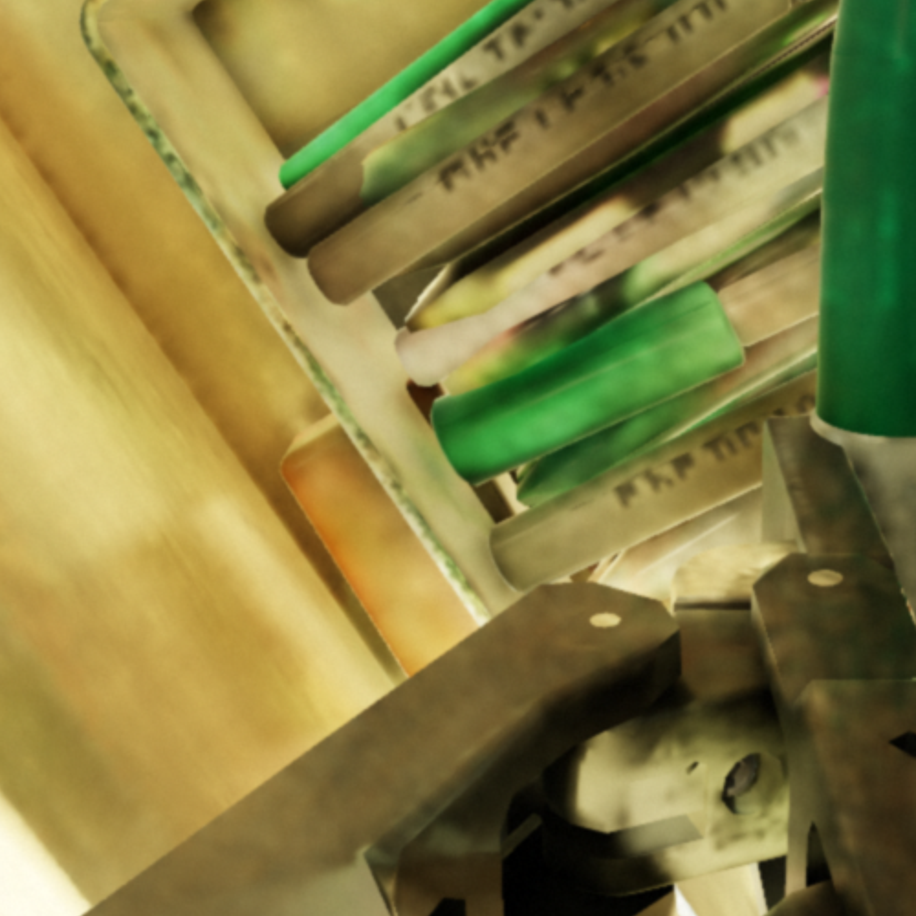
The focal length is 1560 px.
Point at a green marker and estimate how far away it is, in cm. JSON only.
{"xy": [680, 350], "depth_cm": 26.1}
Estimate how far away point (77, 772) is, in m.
0.20
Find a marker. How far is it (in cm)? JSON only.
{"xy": [396, 226], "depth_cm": 25.1}
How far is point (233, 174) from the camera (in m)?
0.26
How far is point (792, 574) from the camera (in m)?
0.12
